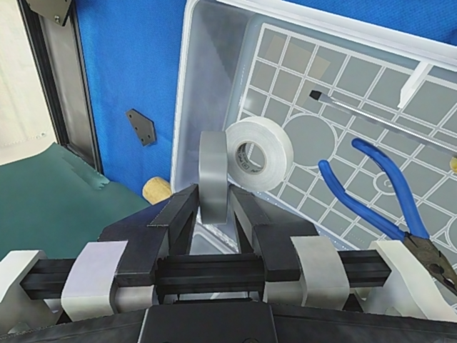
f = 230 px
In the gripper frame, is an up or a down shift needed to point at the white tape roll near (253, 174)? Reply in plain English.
Move the gripper down.
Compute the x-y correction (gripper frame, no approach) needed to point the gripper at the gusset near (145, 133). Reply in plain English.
You'd move 10.5 cm to the left and 2.8 cm down.
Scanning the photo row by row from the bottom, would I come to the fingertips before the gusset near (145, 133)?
Yes.
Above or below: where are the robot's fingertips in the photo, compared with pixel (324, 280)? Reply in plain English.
In the photo, the robot's fingertips are above pixel (324, 280).
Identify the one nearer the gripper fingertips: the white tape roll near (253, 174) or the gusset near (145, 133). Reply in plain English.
The white tape roll is the closer one.
